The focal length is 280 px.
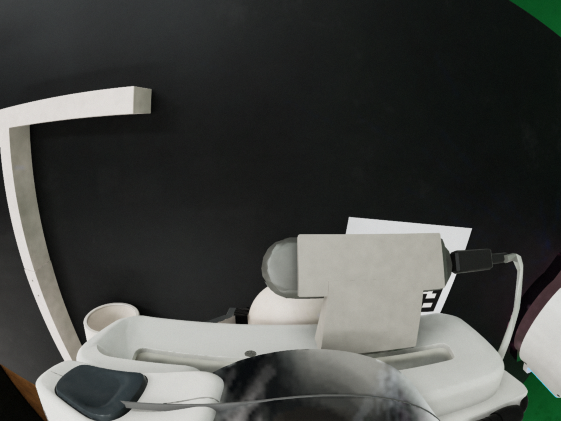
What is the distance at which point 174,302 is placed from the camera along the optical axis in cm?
25.2

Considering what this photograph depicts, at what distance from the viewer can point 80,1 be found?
156 mm

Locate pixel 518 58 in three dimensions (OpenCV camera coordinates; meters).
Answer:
(0.229, -0.146, 0.171)

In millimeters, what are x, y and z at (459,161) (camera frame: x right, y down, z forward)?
(155, -42, 206)

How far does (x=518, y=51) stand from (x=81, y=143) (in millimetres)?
419

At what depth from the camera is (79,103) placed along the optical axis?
16.1cm

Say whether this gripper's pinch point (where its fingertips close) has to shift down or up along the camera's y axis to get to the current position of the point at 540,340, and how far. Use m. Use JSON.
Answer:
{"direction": "down", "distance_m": 0.079}

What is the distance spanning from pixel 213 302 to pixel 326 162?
164 mm

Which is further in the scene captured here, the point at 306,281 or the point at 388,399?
the point at 306,281

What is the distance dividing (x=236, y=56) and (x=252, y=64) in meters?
0.01

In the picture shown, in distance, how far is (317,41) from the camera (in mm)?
178

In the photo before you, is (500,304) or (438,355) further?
(500,304)

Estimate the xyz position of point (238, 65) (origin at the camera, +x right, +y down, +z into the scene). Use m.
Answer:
(-0.031, -0.106, 0.184)

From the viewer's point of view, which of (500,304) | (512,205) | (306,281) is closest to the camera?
(306,281)

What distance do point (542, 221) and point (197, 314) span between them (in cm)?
40.1

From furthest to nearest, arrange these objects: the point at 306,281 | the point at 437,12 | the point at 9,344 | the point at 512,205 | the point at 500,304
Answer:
the point at 9,344, the point at 500,304, the point at 512,205, the point at 437,12, the point at 306,281

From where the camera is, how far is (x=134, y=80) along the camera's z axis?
185 millimetres

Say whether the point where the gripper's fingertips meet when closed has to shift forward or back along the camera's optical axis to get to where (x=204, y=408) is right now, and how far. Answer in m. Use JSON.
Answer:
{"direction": "back", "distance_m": 0.146}

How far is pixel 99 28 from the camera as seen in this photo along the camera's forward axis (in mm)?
168

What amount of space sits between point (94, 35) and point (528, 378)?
1313 mm

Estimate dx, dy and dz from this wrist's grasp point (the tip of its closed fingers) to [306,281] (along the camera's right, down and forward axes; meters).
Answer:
(0.003, -0.052, -0.095)

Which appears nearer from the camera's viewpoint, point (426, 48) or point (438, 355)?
point (438, 355)

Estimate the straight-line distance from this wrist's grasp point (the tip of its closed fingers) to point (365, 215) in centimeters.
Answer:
10.1

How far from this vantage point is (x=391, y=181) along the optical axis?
0.21m

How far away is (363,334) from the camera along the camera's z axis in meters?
0.10

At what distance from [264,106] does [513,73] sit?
0.787ft

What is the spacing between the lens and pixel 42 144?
0.20 meters
